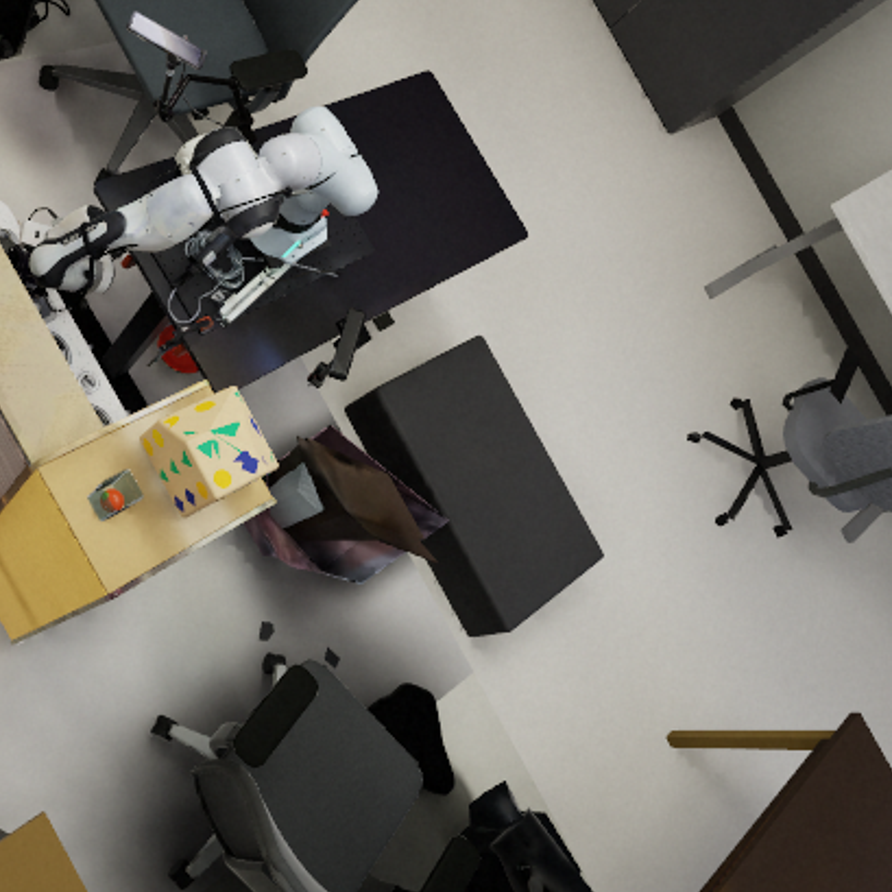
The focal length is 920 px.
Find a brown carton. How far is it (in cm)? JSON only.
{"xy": [350, 513], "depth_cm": 245.8}
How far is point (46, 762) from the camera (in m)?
2.45
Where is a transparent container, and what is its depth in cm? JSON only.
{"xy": [107, 511], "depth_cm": 160.7}
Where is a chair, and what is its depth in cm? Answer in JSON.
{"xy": [310, 736], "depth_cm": 235.2}
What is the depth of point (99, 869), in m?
2.44
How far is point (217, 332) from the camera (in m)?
2.23
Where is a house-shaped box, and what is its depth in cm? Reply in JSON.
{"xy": [206, 469], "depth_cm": 159.4}
